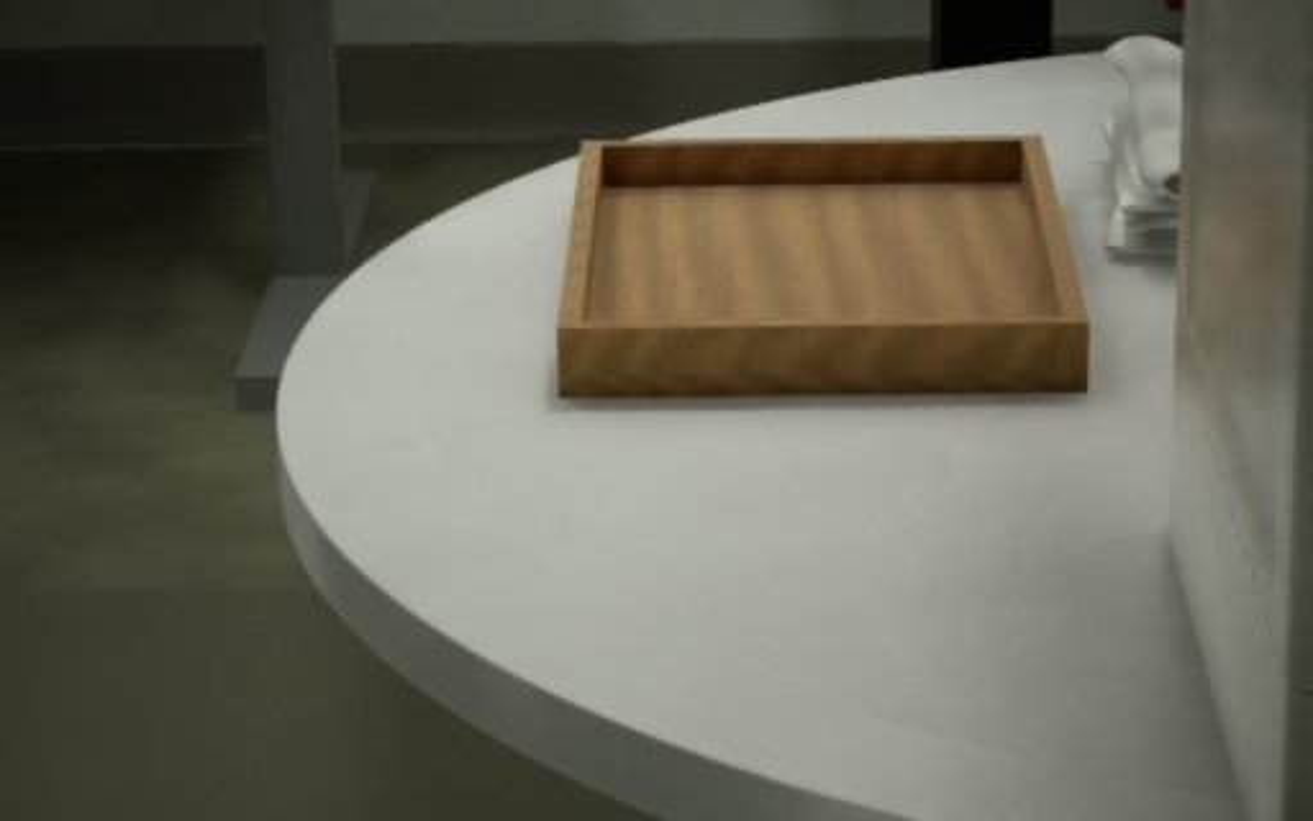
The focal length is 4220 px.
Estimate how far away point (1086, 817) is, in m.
1.11
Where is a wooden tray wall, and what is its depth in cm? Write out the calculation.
Position in the image: (655, 339)
Edge pixels: (556, 347), (1063, 347)
Size in pixels = 1063 - 556 = 507 px
Real size: about 17.2 cm
Distance from the camera = focal length * real size / size in pixels = 4220 * 17.2 / 507 = 143.2 cm
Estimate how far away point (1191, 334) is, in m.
1.24
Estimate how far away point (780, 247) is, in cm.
157.5
